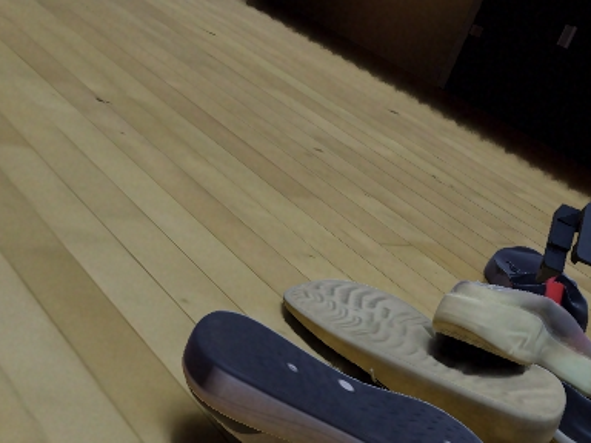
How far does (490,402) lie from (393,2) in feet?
6.823

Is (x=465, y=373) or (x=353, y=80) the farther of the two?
(x=353, y=80)

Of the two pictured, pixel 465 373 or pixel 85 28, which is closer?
pixel 465 373

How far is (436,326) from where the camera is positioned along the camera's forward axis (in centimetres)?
75.2

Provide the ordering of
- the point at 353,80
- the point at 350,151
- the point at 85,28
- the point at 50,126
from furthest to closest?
the point at 353,80 → the point at 85,28 → the point at 350,151 → the point at 50,126

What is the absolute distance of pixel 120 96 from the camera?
1.278m

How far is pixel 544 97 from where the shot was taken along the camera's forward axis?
2781 millimetres

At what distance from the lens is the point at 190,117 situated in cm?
130.9

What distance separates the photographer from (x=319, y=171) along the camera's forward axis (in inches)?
51.23

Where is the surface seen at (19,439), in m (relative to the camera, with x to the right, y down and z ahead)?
(-0.159, 0.126, 0.533)

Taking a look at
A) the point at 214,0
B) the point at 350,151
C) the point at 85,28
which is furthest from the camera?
the point at 214,0

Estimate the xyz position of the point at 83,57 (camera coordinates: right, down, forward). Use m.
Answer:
(-0.319, -0.247, 1.397)

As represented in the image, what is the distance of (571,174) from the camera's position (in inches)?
79.86

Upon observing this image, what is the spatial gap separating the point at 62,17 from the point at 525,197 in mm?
861

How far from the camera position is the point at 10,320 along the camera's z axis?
2.115 feet

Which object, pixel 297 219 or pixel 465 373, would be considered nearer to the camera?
pixel 465 373

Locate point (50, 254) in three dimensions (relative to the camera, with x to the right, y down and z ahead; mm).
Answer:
(-202, 27, 760)

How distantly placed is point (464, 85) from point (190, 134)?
145.2cm

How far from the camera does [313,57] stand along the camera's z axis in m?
2.197

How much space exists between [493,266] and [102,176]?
47.2 centimetres

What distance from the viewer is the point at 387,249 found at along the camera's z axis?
43.18 inches

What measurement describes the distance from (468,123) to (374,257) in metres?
1.160

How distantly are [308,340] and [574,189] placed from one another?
1.223 meters
